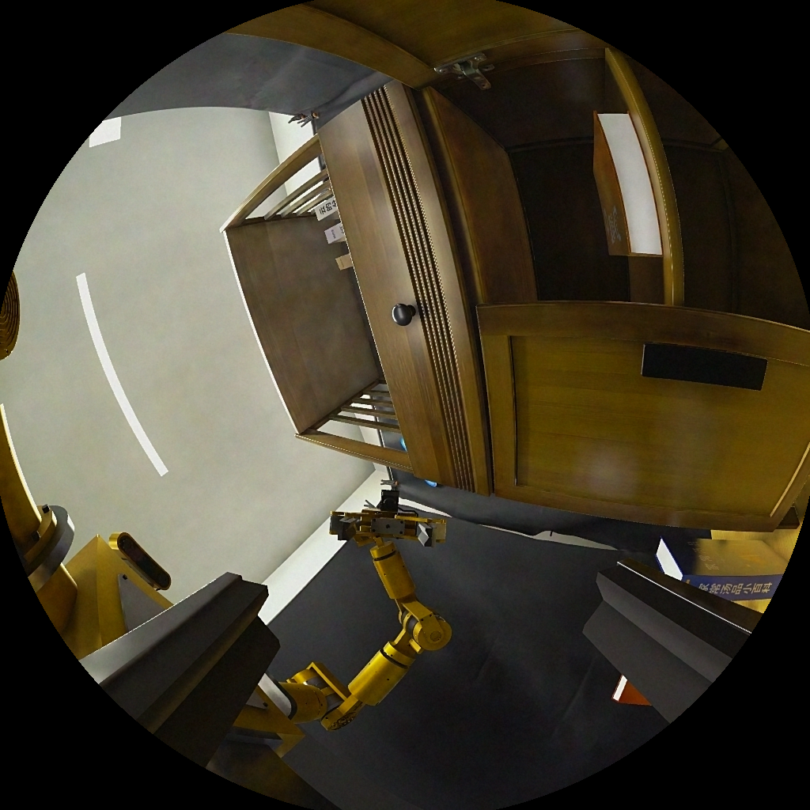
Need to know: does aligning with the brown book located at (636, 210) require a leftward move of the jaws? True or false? false
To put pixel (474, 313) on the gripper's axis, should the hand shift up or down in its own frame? For pointing at pixel (474, 313), the required vertical shift in the gripper's frame is up.
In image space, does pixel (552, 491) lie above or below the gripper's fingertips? In the camera image, pixel (552, 491) is above the gripper's fingertips.
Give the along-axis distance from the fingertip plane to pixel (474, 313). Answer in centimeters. 21.4 cm or so.
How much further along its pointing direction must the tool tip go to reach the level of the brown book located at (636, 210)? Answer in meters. 0.075 m in the pointing direction.
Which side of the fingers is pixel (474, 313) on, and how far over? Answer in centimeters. Best guess: 6.7 cm to the right.
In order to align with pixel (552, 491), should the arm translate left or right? For pixel (552, 491), it's right.
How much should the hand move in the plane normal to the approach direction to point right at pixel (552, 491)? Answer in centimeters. Move 18.8 cm to the right and 3.6 cm down.
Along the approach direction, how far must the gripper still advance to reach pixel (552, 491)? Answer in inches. Estimated 10.9 in.
